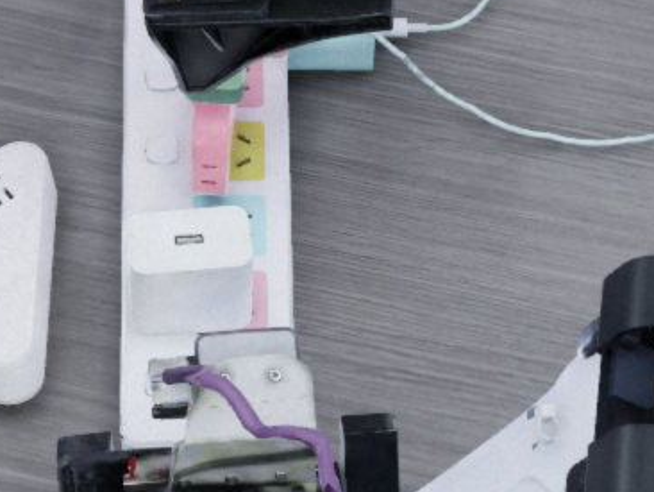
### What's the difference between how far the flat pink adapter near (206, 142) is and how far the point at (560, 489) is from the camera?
0.41 m farther.

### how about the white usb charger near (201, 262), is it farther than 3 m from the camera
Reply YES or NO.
NO

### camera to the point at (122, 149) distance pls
It's roughly 1.40 m from the lens.

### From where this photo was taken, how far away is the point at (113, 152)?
That's 1.40 m.

